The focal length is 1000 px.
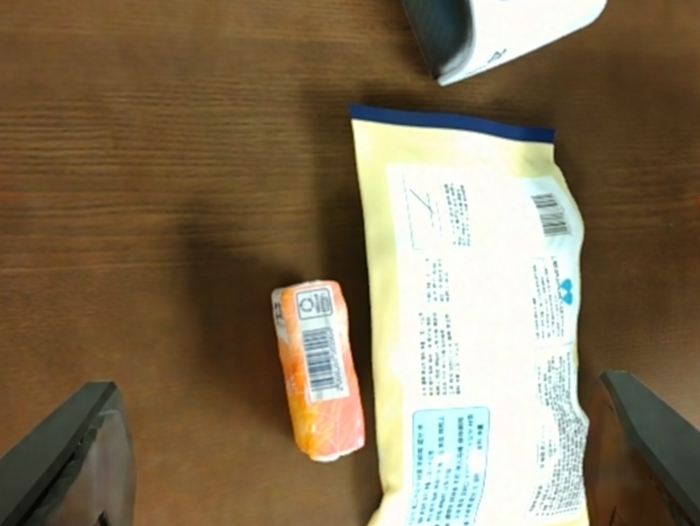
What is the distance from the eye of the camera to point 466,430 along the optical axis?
0.459m

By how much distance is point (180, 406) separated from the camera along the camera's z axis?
0.436 metres

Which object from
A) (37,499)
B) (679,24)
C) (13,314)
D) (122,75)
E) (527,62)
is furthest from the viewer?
(679,24)

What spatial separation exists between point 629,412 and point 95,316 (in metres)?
0.363

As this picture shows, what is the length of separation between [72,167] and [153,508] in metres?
0.150

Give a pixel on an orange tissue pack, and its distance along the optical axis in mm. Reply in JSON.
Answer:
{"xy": [317, 382], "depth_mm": 411}

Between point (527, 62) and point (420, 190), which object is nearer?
point (420, 190)

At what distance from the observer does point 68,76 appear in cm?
42.8

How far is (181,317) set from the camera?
0.440 metres

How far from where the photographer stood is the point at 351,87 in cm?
48.9

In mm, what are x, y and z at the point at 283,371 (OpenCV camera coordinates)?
(-31, 50, 459)

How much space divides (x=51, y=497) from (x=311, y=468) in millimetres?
396

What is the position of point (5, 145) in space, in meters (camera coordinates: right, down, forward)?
(-0.143, -0.049, 0.414)

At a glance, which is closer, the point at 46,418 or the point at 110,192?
the point at 46,418

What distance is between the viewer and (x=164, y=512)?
42.9 centimetres

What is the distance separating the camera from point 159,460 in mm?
430

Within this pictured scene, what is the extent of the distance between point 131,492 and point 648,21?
0.546 meters

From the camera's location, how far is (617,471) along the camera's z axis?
87mm
